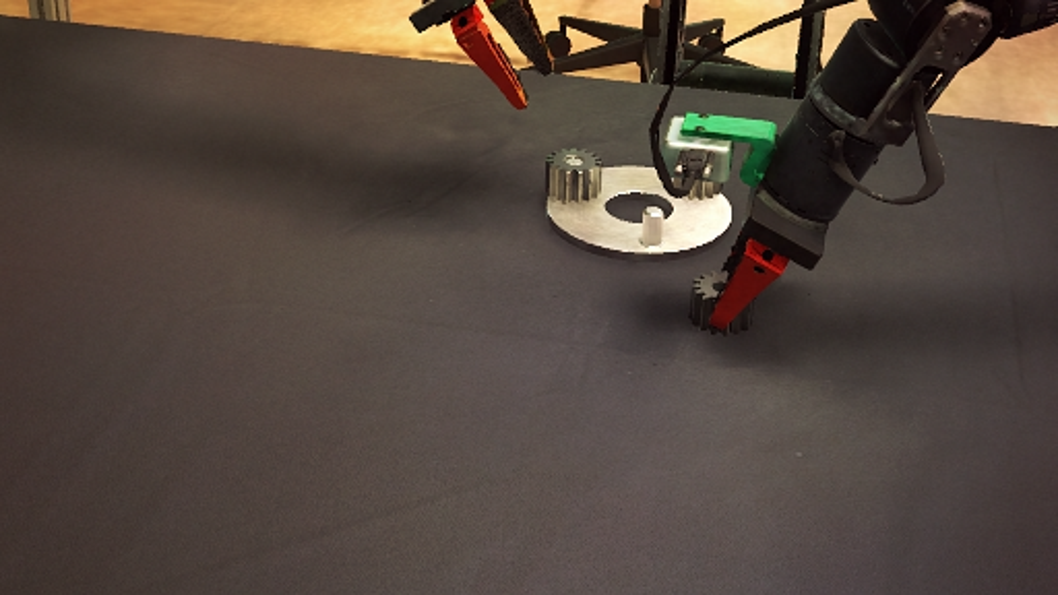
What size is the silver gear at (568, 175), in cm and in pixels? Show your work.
Real span ~ 4.1 cm
Edges: (545, 175), (601, 175)
Span in the image = 601 - 545 = 56 px
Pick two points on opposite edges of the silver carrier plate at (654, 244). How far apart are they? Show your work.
Real span ~ 13.7 cm
Edges: (545, 214), (730, 214)
Span in the image = 730 - 545 = 185 px
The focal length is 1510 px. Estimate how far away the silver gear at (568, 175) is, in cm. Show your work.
Depth = focal length * real span / span in the image = 1510 * 4.1 / 56 = 110.6 cm
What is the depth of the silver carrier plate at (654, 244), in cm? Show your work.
Depth = focal length * real span / span in the image = 1510 * 13.7 / 185 = 111.8 cm
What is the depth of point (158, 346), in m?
0.956
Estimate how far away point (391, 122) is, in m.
1.255
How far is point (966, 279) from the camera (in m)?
1.053
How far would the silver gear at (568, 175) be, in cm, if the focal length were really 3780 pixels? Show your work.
Depth = focal length * real span / span in the image = 3780 * 4.1 / 56 = 276.7 cm
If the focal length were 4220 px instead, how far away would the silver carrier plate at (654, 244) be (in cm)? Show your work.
Depth = focal length * real span / span in the image = 4220 * 13.7 / 185 = 312.5 cm
